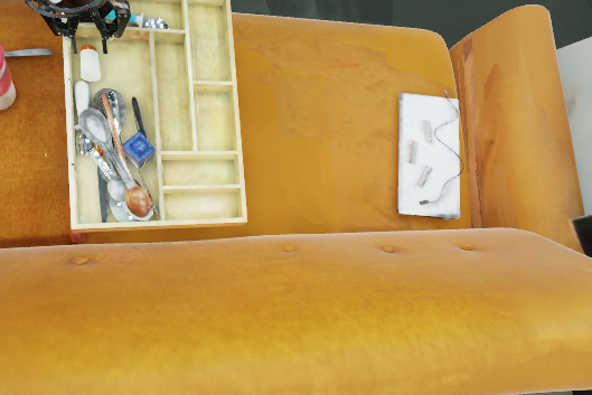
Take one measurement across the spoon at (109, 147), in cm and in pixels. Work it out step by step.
Physical size ~ 16.0 cm
Edge pixels: (84, 109), (135, 186)
Size in pixels = sqrt((135 - 84)**2 + (186 - 109)**2) = 92 px
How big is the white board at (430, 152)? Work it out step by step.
Physical size ~ 30.6 cm
Edge pixels: (430, 218), (431, 96)
Size in pixels = sqrt((431 - 430)**2 + (218 - 96)**2) = 122 px
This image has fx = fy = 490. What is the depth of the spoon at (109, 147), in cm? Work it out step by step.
Depth = focal length * physical size / size in pixels = 490 * 16.0 / 92 = 85.2 cm
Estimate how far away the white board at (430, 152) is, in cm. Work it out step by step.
Depth = focal length * physical size / size in pixels = 490 * 30.6 / 122 = 122.9 cm
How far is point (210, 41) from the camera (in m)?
0.949
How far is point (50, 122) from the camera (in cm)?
96.9
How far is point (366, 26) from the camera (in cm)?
124.7
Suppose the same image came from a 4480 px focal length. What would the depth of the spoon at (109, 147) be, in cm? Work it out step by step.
Depth = focal length * physical size / size in pixels = 4480 * 16.0 / 92 = 779.1 cm
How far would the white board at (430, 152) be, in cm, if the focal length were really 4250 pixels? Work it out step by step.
Depth = focal length * physical size / size in pixels = 4250 * 30.6 / 122 = 1066.0 cm
